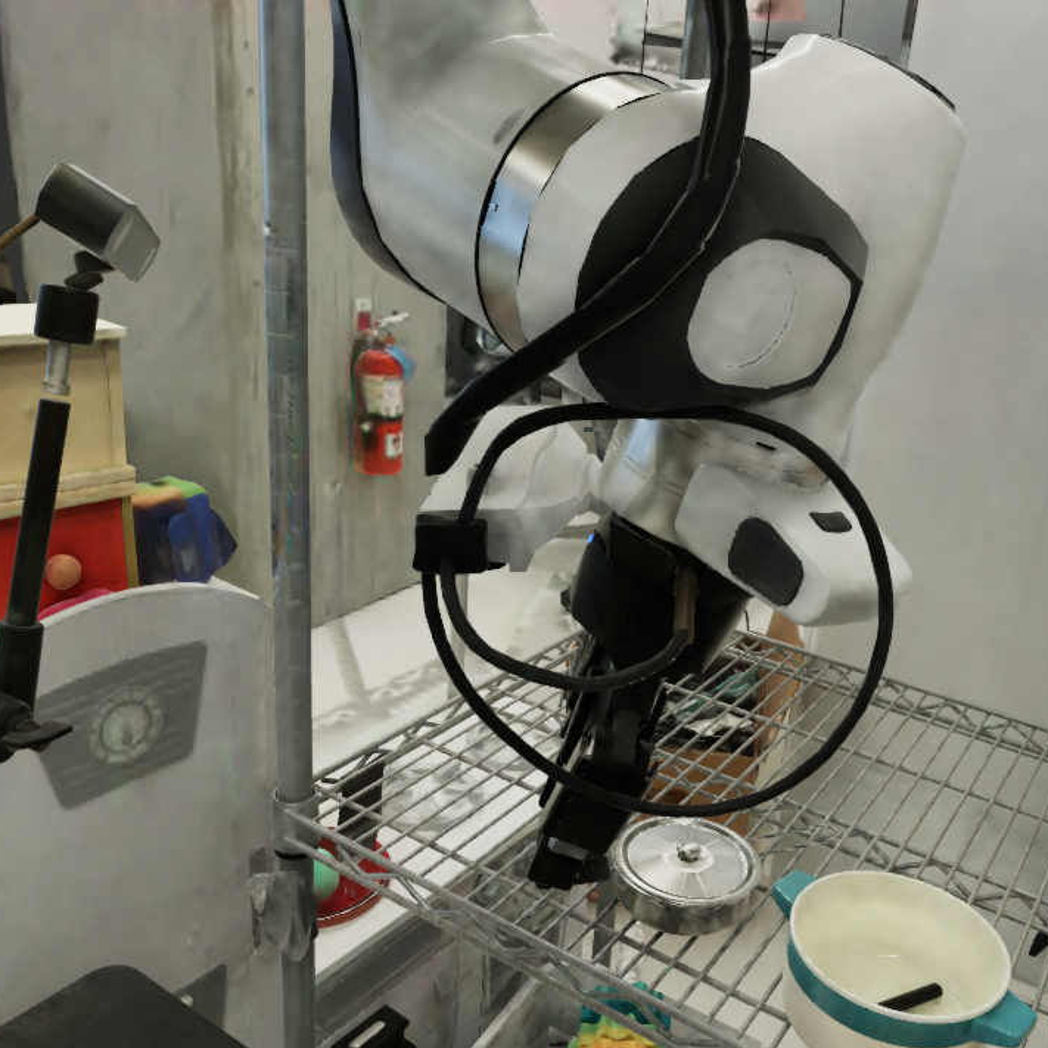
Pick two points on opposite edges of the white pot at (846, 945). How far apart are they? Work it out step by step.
Physical span ≈ 12.6 cm
Edges: (781, 981), (1009, 981)
Span in the image = 1009 − 781 = 228 px
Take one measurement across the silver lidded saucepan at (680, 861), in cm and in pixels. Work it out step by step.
Physical span ≈ 9.8 cm
Edges: (614, 858), (760, 865)
Span in the image = √((760 − 614)² + (865 − 858)²) = 146 px
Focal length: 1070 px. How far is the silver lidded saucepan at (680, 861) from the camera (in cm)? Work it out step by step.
Distance from the camera = focal length × physical span ÷ span in the image = 1070 × 9.8 ÷ 146 = 71.8 cm
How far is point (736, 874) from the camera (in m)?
0.71
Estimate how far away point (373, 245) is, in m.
0.38
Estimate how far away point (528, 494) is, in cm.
38.3
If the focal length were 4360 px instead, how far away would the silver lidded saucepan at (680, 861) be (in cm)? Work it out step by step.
Distance from the camera = focal length × physical span ÷ span in the image = 4360 × 9.8 ÷ 146 = 292.7 cm
